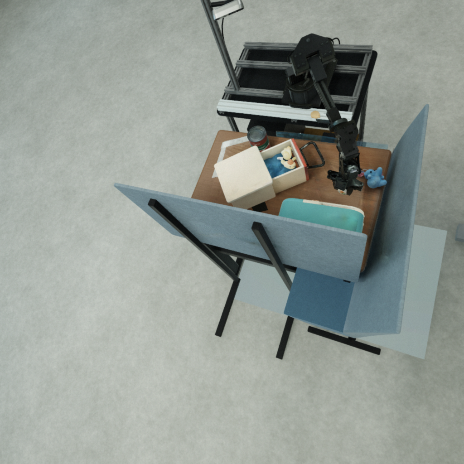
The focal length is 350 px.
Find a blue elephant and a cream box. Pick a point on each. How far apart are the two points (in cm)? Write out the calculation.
Blue elephant: at (374, 181), depth ~ 99.1 cm
Cream box: at (242, 189), depth ~ 103.8 cm
Offset across the image ~ 37.4 cm
Depth offset = 103.8 - 99.1 = 4.7 cm
Straight-line distance = sqrt(offset across the image**2 + depth offset**2) = sqrt(37.4**2 + 4.7**2) = 37.7 cm
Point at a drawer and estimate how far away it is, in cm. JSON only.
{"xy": [292, 176], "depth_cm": 105.6}
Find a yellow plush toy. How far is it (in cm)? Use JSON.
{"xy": [290, 164], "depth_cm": 105.4}
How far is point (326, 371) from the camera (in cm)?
148.4
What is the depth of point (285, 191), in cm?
111.0
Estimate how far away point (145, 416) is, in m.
1.626
